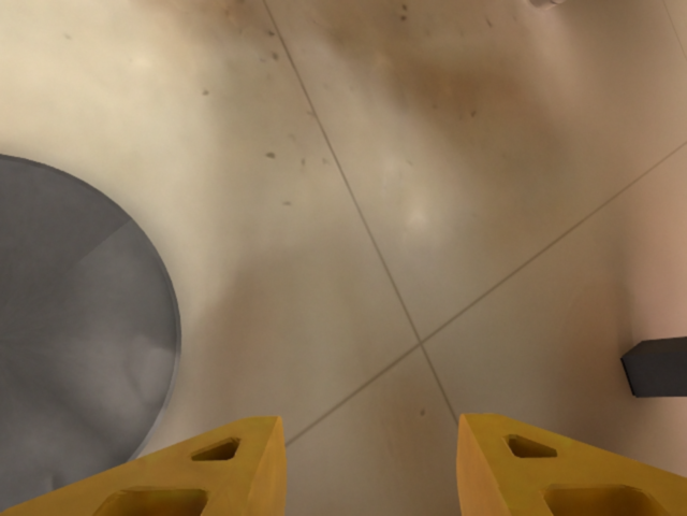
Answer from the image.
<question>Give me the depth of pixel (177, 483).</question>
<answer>7.4 centimeters</answer>
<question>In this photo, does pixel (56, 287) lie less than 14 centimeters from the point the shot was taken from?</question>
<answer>No</answer>
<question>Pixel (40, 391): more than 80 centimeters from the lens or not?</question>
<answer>No</answer>
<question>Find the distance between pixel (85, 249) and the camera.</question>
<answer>35.4 centimeters</answer>
